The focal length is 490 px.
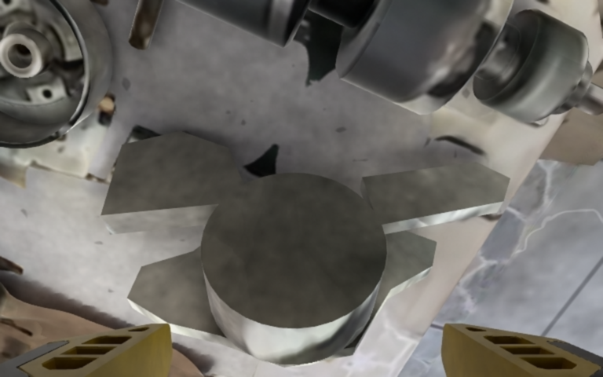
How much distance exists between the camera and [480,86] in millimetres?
192

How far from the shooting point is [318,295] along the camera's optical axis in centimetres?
17.7

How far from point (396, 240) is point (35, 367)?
0.160 metres

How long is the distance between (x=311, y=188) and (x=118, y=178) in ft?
0.265

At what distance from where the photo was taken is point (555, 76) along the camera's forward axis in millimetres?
169

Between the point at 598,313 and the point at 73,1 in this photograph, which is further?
the point at 598,313

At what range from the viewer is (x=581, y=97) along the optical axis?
18.0cm

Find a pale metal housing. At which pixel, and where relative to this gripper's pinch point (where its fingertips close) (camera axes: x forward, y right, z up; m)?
(314,250), offset (0.018, 0.003, 0.028)

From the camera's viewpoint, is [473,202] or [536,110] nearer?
[536,110]

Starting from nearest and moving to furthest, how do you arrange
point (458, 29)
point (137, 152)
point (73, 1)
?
point (458, 29)
point (73, 1)
point (137, 152)

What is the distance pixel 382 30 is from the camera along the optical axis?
0.150m

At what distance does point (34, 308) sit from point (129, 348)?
0.161 metres

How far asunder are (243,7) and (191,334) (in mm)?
133

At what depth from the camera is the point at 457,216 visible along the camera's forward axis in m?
0.206

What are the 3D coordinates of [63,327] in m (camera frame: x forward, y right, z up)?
(0.273, -0.132, -0.077)

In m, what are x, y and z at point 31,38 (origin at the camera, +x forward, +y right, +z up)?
(0.201, -0.110, 0.061)

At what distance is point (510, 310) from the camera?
868 mm

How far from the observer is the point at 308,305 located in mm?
174
